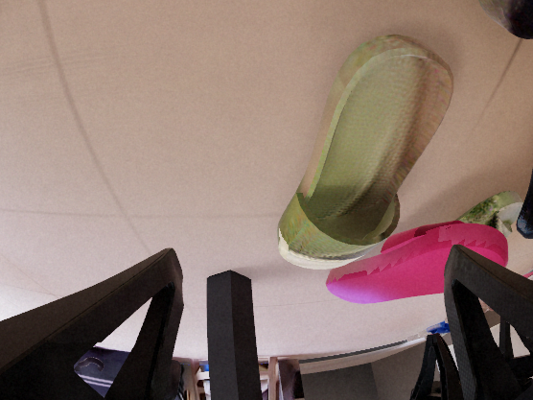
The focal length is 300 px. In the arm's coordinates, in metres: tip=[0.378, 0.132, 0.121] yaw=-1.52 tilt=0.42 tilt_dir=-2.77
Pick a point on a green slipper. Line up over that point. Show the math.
Green slipper: pixel (356, 217)
Where the gripper would land: (281, 82)
Error right in the image ≈ 0.054 m
Error up in the image ≈ -0.131 m
Image right, in the arm's axes = (cos(yaw), sin(yaw)) = (cos(-1.52), sin(-1.52)) = (0.051, -0.999)
Image up, in the arm's axes = (-sin(yaw), cos(yaw)) = (0.999, 0.051)
Move = error right × image right + error up × image up = 0.054 × (0.051, -0.999) + (-0.131) × (0.999, 0.051) = (-0.128, -0.061) m
Goal = tip + move = (0.378, 0.132) + (-0.128, -0.061) = (0.250, 0.071) m
Length of the move = √((-0.128)² + (-0.061)²) = 0.142 m
Lined up before the move (within 0.02 m)? 0.142 ≥ 0.02, so no
